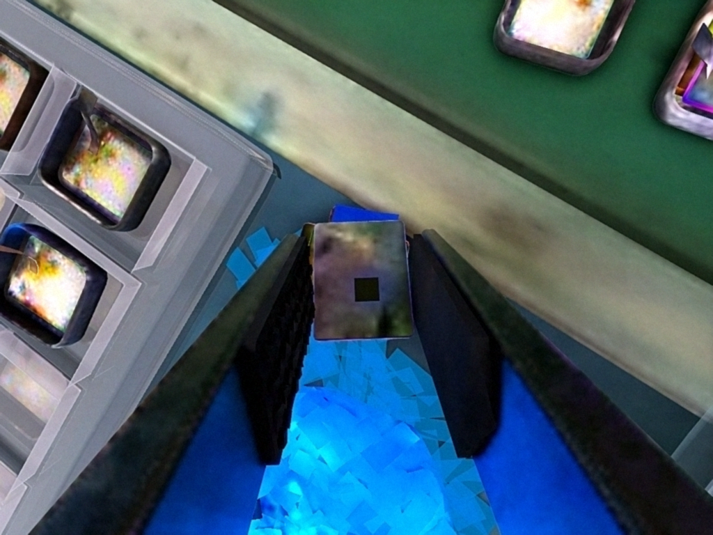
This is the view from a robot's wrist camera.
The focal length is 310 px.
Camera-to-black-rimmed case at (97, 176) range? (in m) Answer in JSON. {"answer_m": 0.127}
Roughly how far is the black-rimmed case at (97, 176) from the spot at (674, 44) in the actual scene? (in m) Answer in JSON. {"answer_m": 0.221}
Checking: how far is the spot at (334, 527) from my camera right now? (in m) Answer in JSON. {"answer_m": 0.125}
